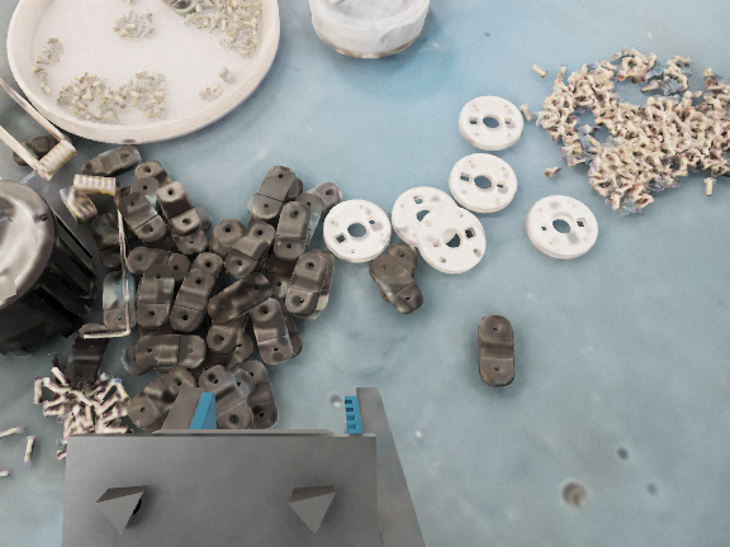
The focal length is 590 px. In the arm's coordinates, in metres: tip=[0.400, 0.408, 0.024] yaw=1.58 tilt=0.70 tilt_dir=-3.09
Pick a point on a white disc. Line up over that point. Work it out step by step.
White disc: pixel (576, 210)
Where the gripper would land: (290, 446)
Offset right in the image: about 0.107 m
Offset up in the image: about 0.085 m
Image right, in the arm's axes = (cos(yaw), sin(yaw)) = (cos(1.58), sin(1.58)) = (-0.009, 1.000)
Image up, in the arm's axes = (-sin(yaw), cos(yaw)) = (-1.000, -0.009)
Move = offset right * image right + offset up * image up = 0.107 * (-0.009, 1.000) + 0.085 * (-1.000, -0.009) = (-0.086, 0.106) m
New position = tip + move = (0.400, 0.408) + (-0.086, 0.106) = (0.314, 0.514) m
Length of the move = sqrt((-0.086)^2 + 0.106^2) = 0.136 m
Lined up to begin with (within 0.02 m)? 0.136 >= 0.02, so no
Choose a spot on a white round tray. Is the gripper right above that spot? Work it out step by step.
White round tray: pixel (188, 52)
Where the gripper would land: (290, 446)
Offset right in the image: about -0.047 m
Offset up in the image: about 0.169 m
Image right, in the arm's axes = (cos(yaw), sin(yaw)) = (cos(1.58), sin(1.58)) = (-0.009, 1.000)
Image up, in the arm's axes = (-sin(yaw), cos(yaw)) = (-1.000, -0.009)
Move = offset right * image right + offset up * image up = -0.047 * (-0.009, 1.000) + 0.169 * (-1.000, -0.009) = (-0.169, -0.049) m
New position = tip + move = (0.400, 0.408) + (-0.169, -0.049) = (0.231, 0.359) m
Length of the move = sqrt((-0.169)^2 + (-0.049)^2) = 0.176 m
Lined up (within 0.02 m)? 0.176 >= 0.02, so no
